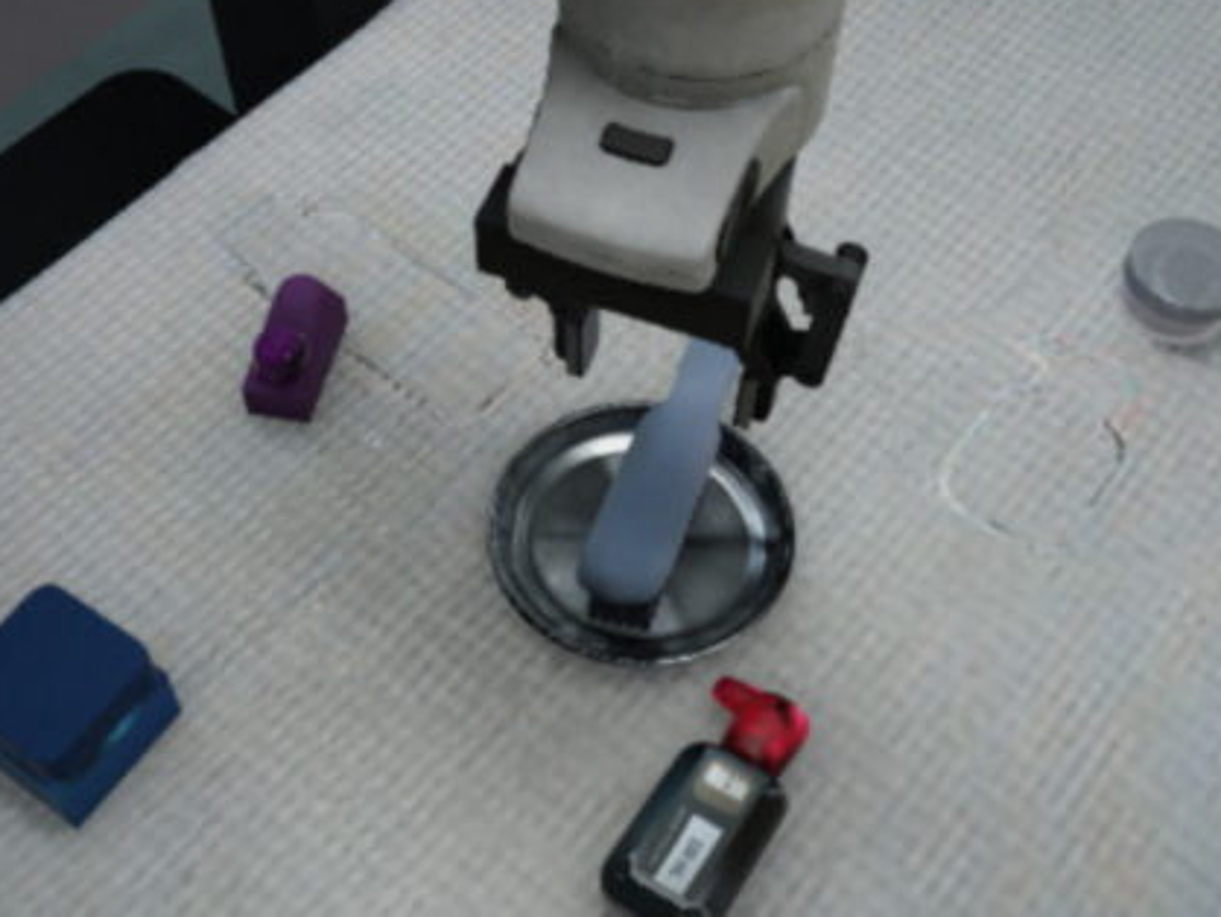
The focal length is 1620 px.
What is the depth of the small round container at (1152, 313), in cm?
79.4
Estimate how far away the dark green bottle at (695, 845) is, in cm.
63.6
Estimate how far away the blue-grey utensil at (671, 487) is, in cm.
71.8
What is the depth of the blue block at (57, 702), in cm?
69.2
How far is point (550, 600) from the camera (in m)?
0.739
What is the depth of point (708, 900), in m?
0.633
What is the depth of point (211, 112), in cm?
169.1
